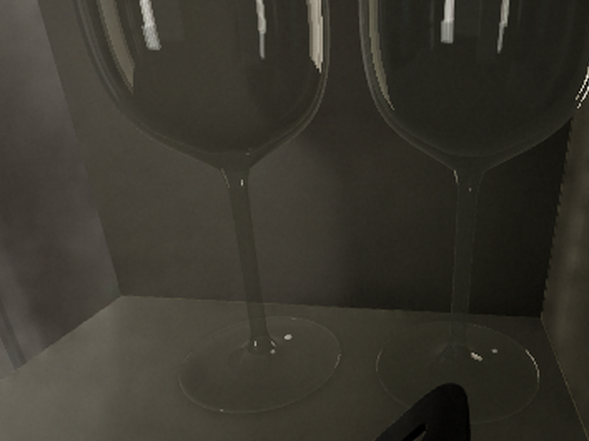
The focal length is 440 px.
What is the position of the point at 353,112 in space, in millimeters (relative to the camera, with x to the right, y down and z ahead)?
(34, -57, 242)

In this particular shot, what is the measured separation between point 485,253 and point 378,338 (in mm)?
80

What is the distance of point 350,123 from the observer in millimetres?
244

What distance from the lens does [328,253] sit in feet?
0.894

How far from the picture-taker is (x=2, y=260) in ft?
1.933

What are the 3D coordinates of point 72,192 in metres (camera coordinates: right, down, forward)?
(-0.228, -0.026, 0.537)

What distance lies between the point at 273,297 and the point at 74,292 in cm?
37.4

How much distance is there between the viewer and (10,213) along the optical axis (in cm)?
56.2

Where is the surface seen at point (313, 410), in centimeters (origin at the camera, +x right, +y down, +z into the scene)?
(1.0, 8.7, 19.4)

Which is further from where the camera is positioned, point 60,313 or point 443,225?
point 60,313

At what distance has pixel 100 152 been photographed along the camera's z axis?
0.300 m

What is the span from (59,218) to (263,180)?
14.40 inches

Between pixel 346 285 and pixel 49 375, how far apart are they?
6.45 inches

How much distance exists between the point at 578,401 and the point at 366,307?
13.6cm

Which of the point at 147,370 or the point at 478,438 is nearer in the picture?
the point at 478,438

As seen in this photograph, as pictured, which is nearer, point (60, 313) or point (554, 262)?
point (554, 262)

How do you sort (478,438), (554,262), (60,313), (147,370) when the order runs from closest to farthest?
1. (478,438)
2. (554,262)
3. (147,370)
4. (60,313)

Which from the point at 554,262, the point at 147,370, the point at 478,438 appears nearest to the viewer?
the point at 478,438

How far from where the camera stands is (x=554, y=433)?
15.8cm

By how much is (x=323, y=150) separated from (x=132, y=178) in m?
0.123

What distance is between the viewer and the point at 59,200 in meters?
0.544

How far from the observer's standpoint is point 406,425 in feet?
0.357

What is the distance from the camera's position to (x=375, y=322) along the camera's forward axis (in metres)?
0.259
